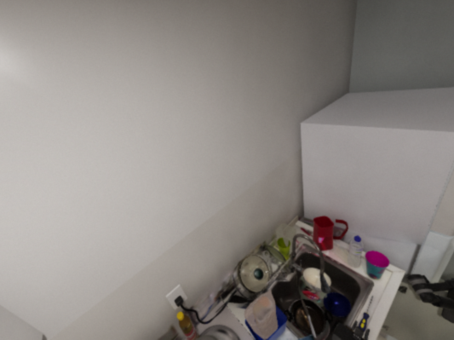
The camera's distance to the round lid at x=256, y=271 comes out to 109.1 cm.
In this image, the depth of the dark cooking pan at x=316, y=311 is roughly 106.6 cm.
